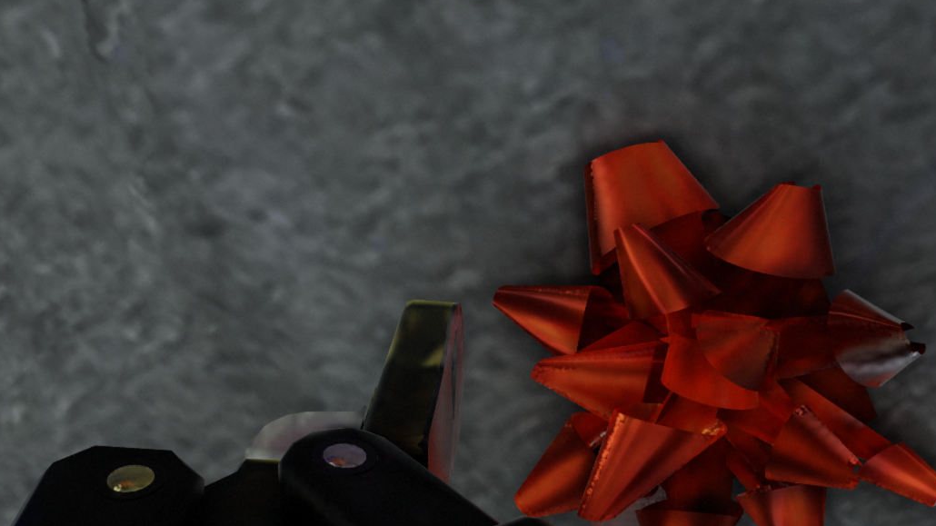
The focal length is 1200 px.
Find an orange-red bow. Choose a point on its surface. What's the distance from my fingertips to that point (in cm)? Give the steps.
Where the fingertips would meet: pixel (773, 353), depth ~ 17.0 cm
Orange-red bow: pixel (711, 345), depth ~ 15.9 cm
Forward = object depth - fingertip depth = 15.9 - 17.0 = -1.1 cm
Right of the fingertips ~ -1.0 cm
Down from the fingertips ~ -0.2 cm
Total distance = sqrt(forward**2 + right**2 + down**2) = sqrt((-1.1)**2 + (-1.0)**2 + (-0.2)**2) = 1.5 cm
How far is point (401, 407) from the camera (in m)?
0.127
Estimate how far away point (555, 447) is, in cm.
17.7
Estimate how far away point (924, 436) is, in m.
0.195
